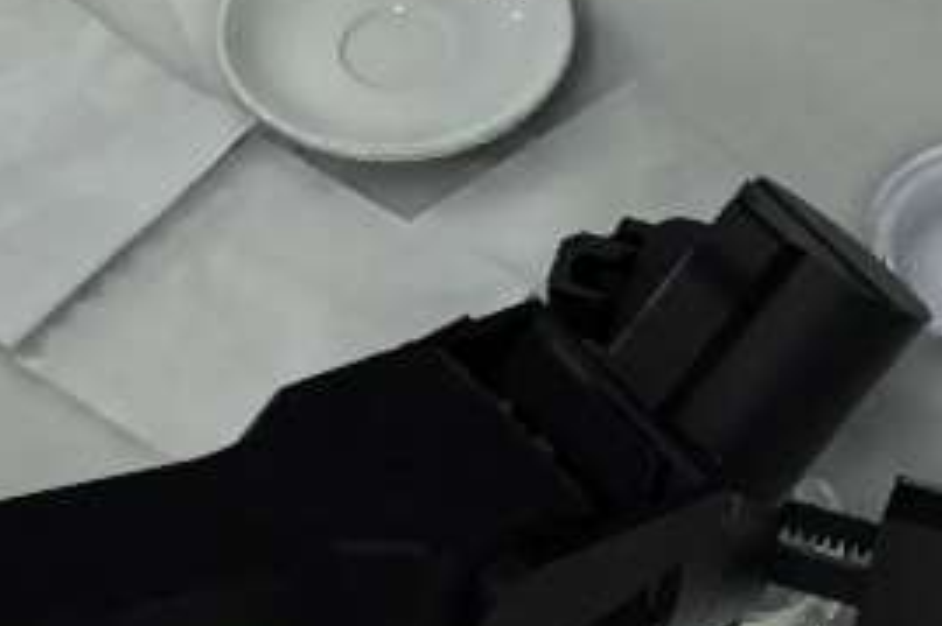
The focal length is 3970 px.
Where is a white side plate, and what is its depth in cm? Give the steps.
Location: (474, 22)
Opposite edges: (217, 31), (573, 31)
Apparent size = 573 - 217 = 356 px
True size ~ 12.1 cm
Depth = focal length * true size / apparent size = 3970 * 12.1 / 356 = 134.9 cm
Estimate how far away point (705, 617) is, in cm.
100.9
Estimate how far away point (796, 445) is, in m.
0.959
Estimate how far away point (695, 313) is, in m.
0.944
